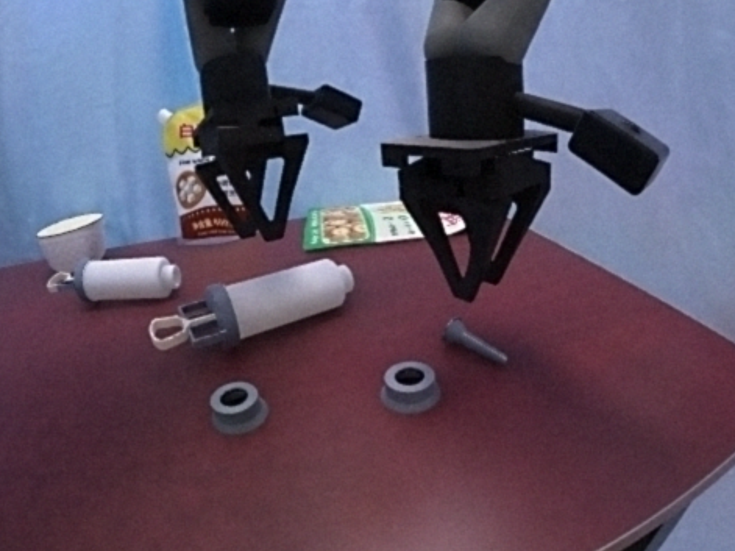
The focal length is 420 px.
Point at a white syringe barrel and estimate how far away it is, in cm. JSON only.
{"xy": [280, 302], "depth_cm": 31.7}
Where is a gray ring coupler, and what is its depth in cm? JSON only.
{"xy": [395, 394], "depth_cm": 23.5}
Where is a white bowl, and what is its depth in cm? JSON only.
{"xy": [75, 238], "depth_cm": 46.3}
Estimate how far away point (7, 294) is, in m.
0.416
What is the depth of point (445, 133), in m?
0.218
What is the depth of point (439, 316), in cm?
34.3
